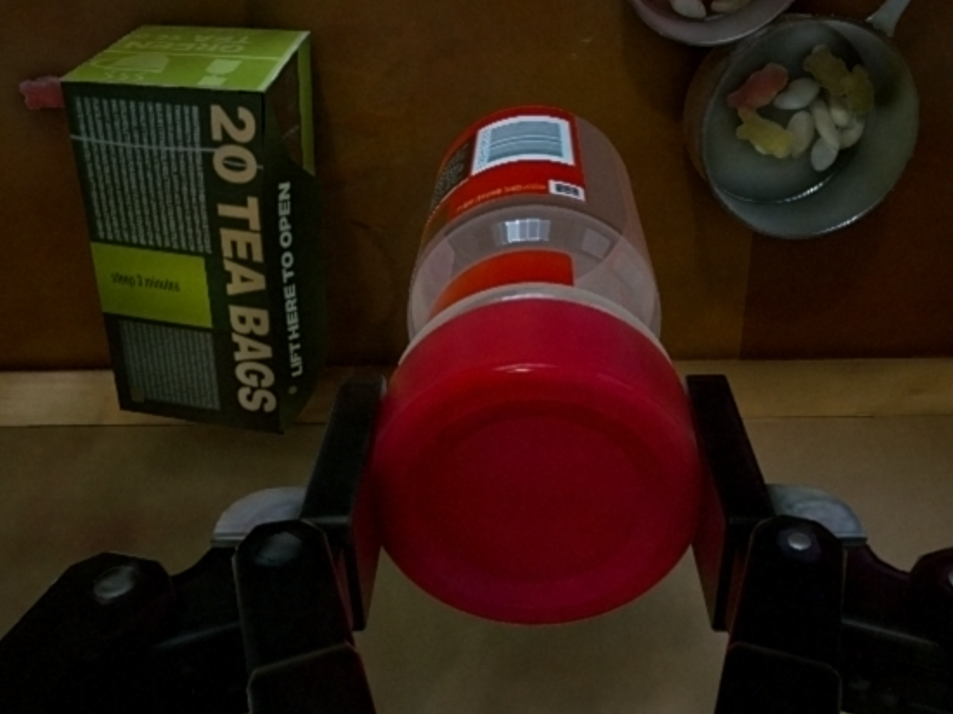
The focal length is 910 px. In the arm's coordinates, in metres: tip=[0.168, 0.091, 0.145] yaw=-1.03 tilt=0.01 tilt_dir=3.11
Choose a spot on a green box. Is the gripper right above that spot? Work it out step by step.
Green box: pixel (222, 200)
Going straight down, the gripper lands at: (533, 194)
Offset right in the image ≈ -0.107 m
Offset up in the image ≈ -0.026 m
Image right, in the arm's axes = (cos(yaw), sin(yaw)) = (cos(-1.03), sin(-1.03)) = (0.515, -0.857)
Image up, in the arm's axes = (-sin(yaw), cos(yaw)) = (0.857, 0.515)
Move = offset right · image right + offset up · image up = -0.107 · (0.515, -0.857) + (-0.026) · (0.857, 0.515) = (-0.077, 0.078) m
Goal = tip + move = (0.168, 0.091) + (-0.077, 0.078) = (0.091, 0.169) m
Length of the move = √((-0.077)² + 0.078²) = 0.110 m
Lined up (within 0.02 m)? 0.110 ≥ 0.02, so no
